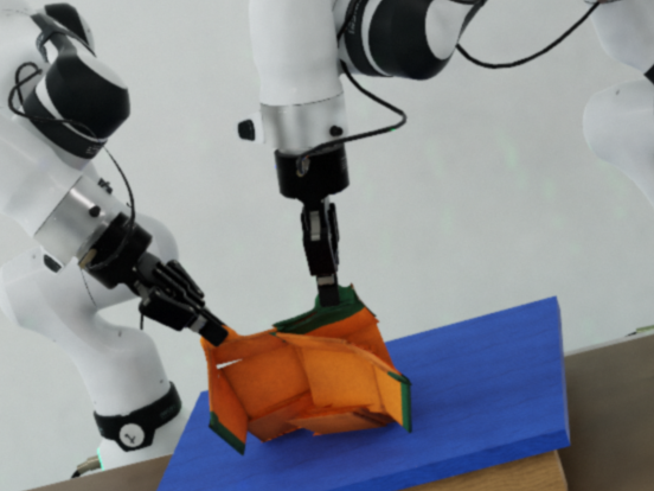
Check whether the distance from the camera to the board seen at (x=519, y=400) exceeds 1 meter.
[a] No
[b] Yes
[b] Yes

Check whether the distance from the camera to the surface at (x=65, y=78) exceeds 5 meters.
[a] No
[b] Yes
[a] No

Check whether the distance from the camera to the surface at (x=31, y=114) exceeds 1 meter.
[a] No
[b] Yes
[b] Yes

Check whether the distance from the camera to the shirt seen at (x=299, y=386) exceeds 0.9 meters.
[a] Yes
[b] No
[a] Yes

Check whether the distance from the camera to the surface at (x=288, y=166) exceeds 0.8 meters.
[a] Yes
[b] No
[a] Yes

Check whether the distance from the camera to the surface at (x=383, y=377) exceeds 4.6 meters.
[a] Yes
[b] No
[b] No

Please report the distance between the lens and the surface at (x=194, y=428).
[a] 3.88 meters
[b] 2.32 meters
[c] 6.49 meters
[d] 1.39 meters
[b] 2.32 meters

